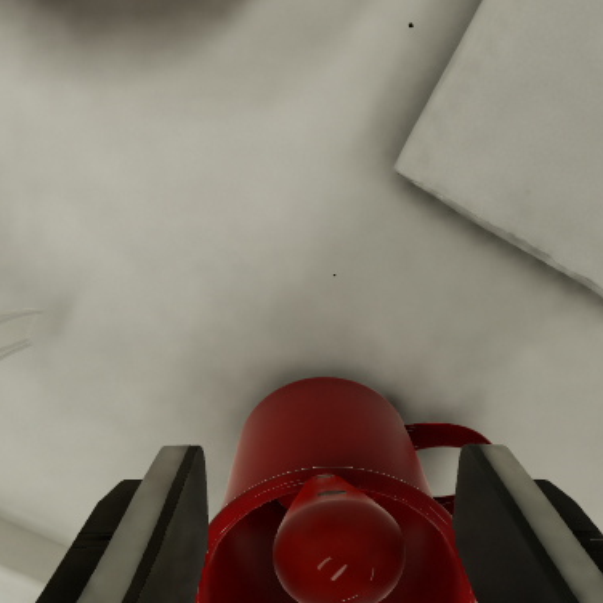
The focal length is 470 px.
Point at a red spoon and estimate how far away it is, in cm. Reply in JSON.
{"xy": [342, 539], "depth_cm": 5.6}
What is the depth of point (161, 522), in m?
0.060
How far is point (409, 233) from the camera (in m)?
0.197
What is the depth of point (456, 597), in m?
0.150
